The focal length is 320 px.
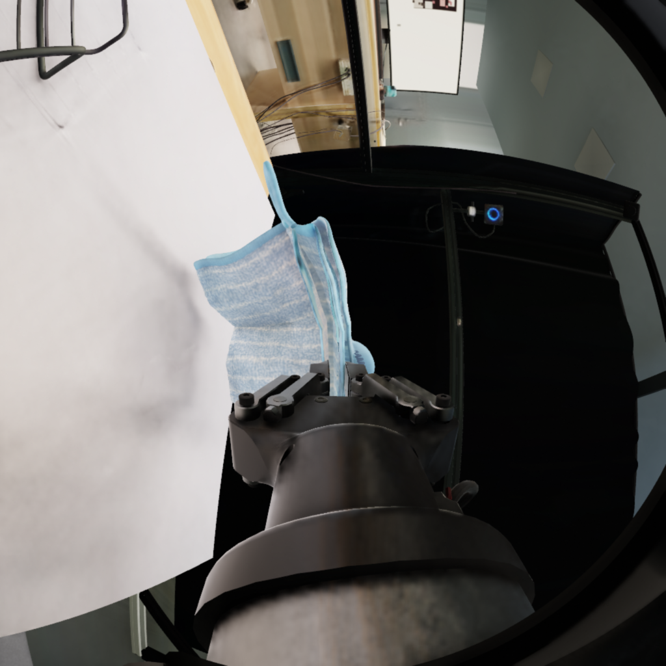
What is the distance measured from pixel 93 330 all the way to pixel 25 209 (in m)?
0.091

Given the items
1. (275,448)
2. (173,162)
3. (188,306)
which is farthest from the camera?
(188,306)

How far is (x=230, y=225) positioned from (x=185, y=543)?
13.96 inches

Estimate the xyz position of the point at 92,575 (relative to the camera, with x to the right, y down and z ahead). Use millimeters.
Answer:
(-171, 173, 139)

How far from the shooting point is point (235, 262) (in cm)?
23.5

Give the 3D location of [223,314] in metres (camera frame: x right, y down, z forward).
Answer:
(-0.095, -0.016, 0.271)

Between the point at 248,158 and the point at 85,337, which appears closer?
the point at 85,337

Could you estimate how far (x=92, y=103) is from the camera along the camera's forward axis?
0.426 feet

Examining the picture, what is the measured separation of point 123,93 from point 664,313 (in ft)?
5.485

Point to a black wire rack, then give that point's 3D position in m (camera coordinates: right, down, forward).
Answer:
[116, 38], at (-0.111, -0.152, 0.090)

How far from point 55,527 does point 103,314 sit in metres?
0.145

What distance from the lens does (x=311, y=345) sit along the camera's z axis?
9.81 inches

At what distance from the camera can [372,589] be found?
32 millimetres

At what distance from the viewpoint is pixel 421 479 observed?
0.075 meters

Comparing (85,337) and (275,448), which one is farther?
(85,337)

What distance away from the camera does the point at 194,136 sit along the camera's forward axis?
25.1 centimetres

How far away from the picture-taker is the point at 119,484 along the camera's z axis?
188 millimetres

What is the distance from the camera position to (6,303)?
105 mm
